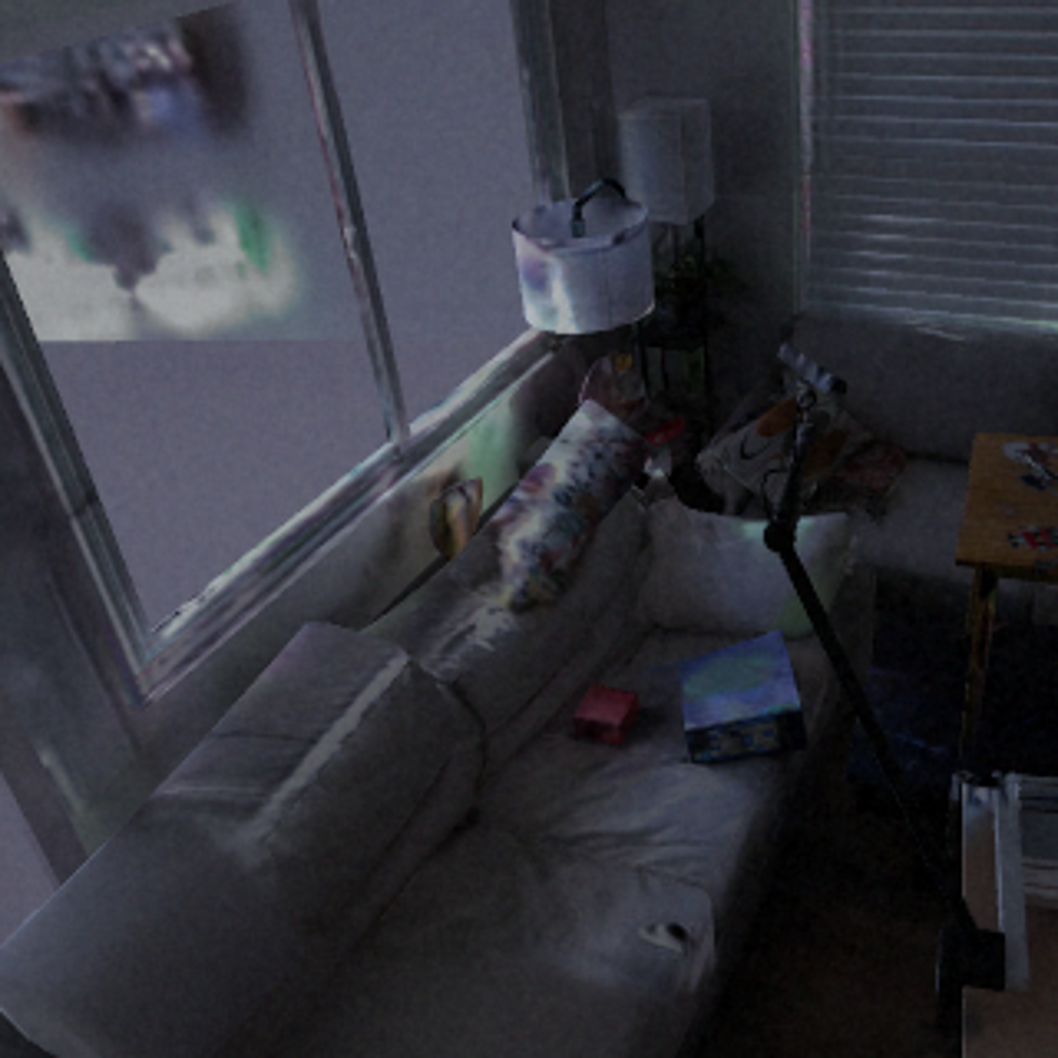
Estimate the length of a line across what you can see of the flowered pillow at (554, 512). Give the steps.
Real span ~ 21.0 cm
Edge pixels: (519, 484), (585, 537)
Apparent span = sqrt((585 - 519)**2 + (537 - 484)**2) = 85 px
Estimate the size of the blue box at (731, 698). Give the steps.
Real span ~ 26.1 cm
Edge pixels: (681, 707), (796, 688)
Apparent span = sqrt((796 - 681)**2 + (707 - 688)**2) = 117 px
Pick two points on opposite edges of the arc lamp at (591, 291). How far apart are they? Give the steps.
Real span ~ 34.5 cm
Edge pixels: (522, 297), (654, 287)
Apparent span = sqrt((654 - 522)**2 + (297 - 287)**2) = 132 px
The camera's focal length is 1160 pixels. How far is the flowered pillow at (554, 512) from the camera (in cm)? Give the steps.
Depth = focal length * real span / apparent span = 1160 * 21.0 / 85 = 286.6 cm
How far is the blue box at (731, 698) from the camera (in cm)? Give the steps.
Depth = focal length * real span / apparent span = 1160 * 26.1 / 117 = 258.8 cm
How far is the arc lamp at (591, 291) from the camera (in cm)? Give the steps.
Depth = focal length * real span / apparent span = 1160 * 34.5 / 132 = 303.2 cm
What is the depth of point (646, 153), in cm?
342.7
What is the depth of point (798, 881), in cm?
273.1
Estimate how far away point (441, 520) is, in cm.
285.2
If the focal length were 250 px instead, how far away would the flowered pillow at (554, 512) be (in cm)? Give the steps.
Depth = focal length * real span / apparent span = 250 * 21.0 / 85 = 61.8 cm
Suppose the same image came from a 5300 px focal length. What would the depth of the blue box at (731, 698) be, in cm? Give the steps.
Depth = focal length * real span / apparent span = 5300 * 26.1 / 117 = 1182.3 cm
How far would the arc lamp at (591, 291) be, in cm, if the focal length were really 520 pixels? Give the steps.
Depth = focal length * real span / apparent span = 520 * 34.5 / 132 = 135.9 cm
